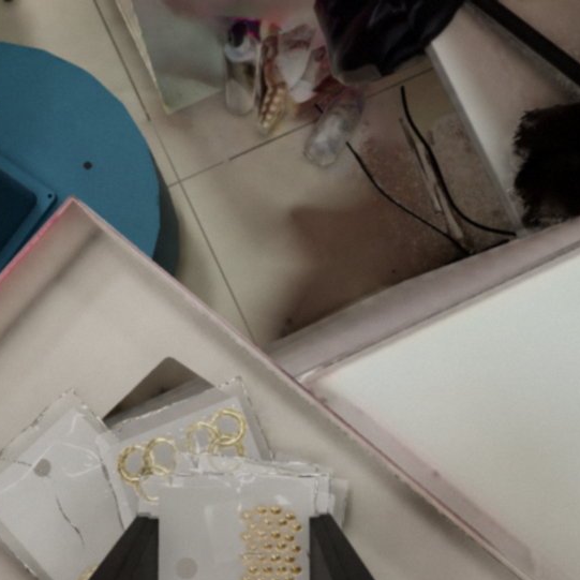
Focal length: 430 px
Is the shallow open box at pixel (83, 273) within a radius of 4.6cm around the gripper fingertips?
no
